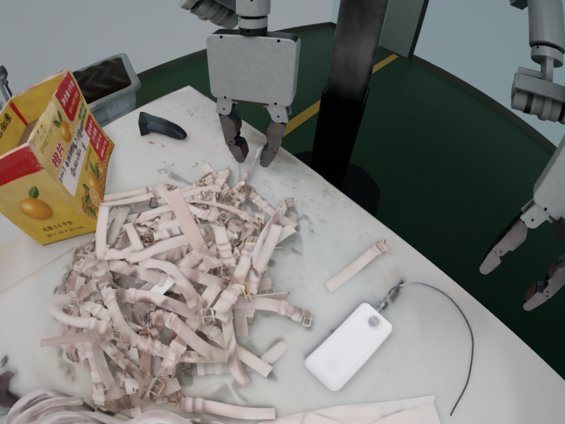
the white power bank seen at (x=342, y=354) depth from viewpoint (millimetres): 384
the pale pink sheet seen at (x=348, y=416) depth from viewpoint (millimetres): 340
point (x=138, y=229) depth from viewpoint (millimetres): 452
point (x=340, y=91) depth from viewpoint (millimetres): 779
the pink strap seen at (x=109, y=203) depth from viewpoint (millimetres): 487
